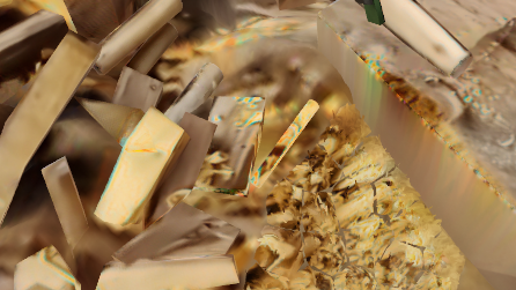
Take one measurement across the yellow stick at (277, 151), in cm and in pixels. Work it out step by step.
Physical size ~ 12.9 cm
Edge pixels: (254, 184), (315, 101)
Apparent size = sqrt((315 - 254)**2 + (184 - 101)**2) = 103 px
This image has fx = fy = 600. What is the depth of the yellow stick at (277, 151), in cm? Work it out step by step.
Depth = focal length * physical size / apparent size = 600 * 12.9 / 103 = 75.1 cm
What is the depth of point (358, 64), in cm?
70.2
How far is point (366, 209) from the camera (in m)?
0.75
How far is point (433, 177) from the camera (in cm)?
72.1
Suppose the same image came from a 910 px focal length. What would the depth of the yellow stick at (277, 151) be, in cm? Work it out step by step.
Depth = focal length * physical size / apparent size = 910 * 12.9 / 103 = 114.0 cm
